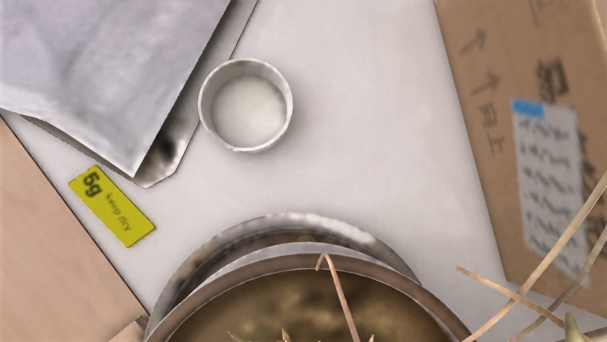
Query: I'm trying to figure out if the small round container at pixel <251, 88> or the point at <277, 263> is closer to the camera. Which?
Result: point at <277, 263>
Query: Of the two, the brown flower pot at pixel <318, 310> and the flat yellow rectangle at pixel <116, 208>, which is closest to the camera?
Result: brown flower pot
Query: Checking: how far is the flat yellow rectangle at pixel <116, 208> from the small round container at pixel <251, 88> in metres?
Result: 0.179
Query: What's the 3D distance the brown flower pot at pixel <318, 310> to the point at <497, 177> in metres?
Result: 0.247
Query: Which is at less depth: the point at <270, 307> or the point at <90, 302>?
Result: point at <270, 307>
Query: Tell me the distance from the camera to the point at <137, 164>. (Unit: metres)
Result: 0.419
